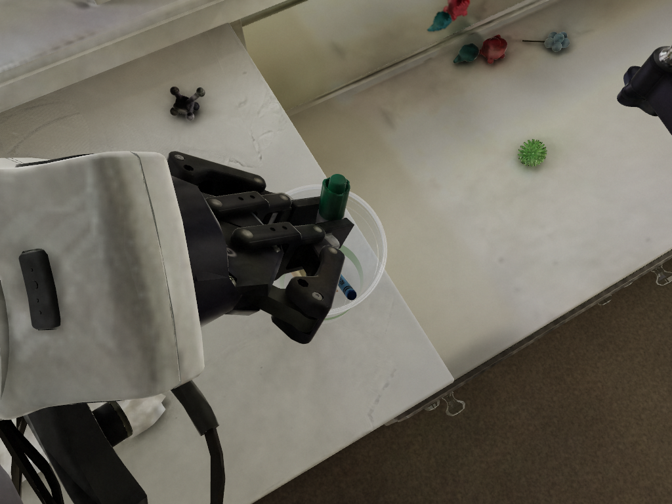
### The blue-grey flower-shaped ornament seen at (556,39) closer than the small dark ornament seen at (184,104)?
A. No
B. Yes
A

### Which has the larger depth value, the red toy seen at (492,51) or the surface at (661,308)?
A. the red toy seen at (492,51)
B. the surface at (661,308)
B

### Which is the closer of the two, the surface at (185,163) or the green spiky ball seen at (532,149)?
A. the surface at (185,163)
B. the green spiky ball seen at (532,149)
A

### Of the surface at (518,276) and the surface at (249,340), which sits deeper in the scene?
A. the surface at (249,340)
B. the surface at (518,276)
B

